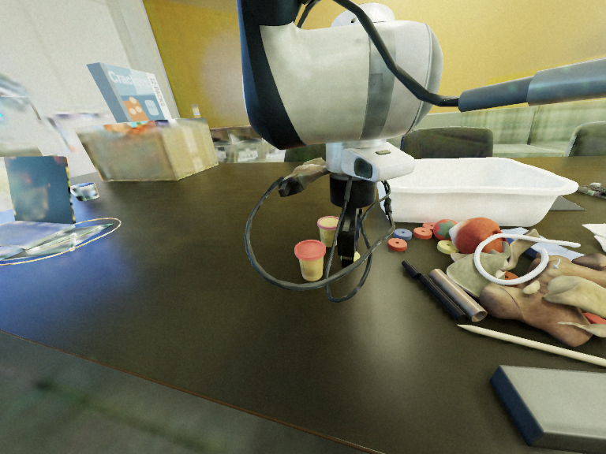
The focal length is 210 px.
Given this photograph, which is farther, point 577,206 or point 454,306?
point 577,206

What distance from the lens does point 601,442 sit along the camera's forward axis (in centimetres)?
15.9

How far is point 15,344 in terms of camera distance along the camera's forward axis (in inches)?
45.02

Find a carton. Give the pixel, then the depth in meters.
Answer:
(149,158), 1.086 meters

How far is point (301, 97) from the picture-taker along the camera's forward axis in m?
0.17

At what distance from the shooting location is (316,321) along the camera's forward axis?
0.30 metres

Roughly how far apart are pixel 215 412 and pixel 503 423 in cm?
97.4

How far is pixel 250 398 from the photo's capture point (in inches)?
8.79

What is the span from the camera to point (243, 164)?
4.505 ft

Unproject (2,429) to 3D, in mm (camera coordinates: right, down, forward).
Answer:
(-1168, 790, 813)

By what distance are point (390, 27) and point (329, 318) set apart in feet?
1.06

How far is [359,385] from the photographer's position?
0.744 ft

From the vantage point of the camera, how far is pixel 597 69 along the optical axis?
6.1cm

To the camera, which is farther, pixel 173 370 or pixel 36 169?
pixel 36 169

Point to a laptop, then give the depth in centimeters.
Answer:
[30,188], 69.2 centimeters

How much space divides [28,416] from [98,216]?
0.90 m

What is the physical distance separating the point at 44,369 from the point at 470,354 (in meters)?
1.73

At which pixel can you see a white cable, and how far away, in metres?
(536, 271), 0.288 metres

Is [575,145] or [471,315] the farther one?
[575,145]

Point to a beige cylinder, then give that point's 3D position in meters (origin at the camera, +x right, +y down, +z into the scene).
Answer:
[474, 307], at (0.226, 0.107, 0.276)

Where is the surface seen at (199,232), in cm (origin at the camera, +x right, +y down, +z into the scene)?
(-28.3, 1.4, 57.1)
